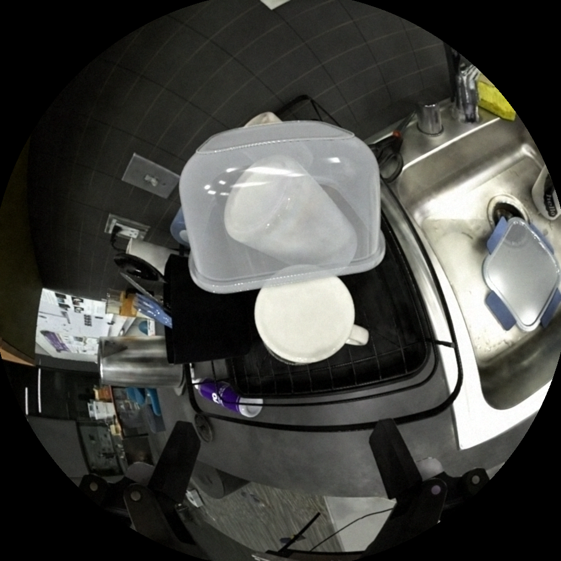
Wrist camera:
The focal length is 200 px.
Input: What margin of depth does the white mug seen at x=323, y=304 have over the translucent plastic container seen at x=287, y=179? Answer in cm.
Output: The white mug seen at x=323, y=304 sits 4.4 cm further back.
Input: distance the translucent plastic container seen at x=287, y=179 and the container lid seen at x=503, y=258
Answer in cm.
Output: About 39.5 cm, straight-line.
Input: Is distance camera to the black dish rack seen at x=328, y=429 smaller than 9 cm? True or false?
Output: false
